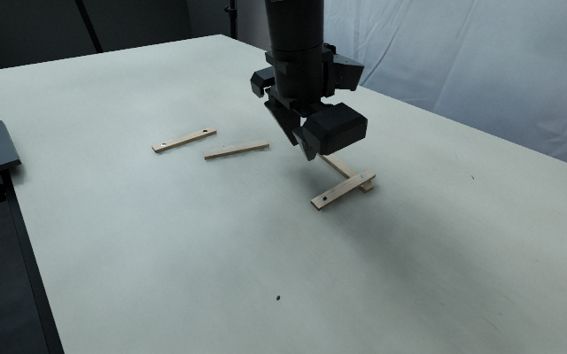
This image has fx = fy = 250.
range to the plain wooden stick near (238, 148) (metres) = 0.42
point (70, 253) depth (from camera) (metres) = 0.27
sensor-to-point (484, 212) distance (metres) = 0.34
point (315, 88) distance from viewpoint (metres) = 0.28
